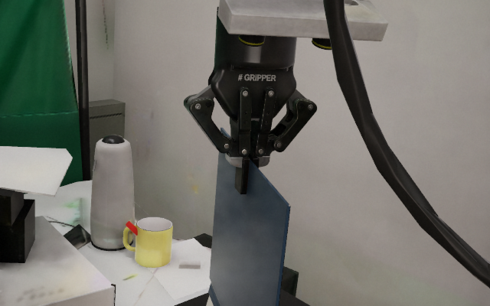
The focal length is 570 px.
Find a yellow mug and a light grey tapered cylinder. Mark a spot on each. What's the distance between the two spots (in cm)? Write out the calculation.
Yellow mug: at (151, 250), depth ≈ 126.7 cm
Light grey tapered cylinder: at (116, 170), depth ≈ 129.3 cm
Difference across the image ≈ 19.6 cm
Depth difference = 129.3 - 126.7 = 2.6 cm
Total distance = √(difference across the image² + depth difference²) = √(19.6² + 2.6²) = 19.8 cm
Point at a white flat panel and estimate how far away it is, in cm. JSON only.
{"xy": [44, 173], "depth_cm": 108.5}
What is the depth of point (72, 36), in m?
2.23
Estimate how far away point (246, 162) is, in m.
0.55
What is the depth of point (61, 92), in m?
1.65
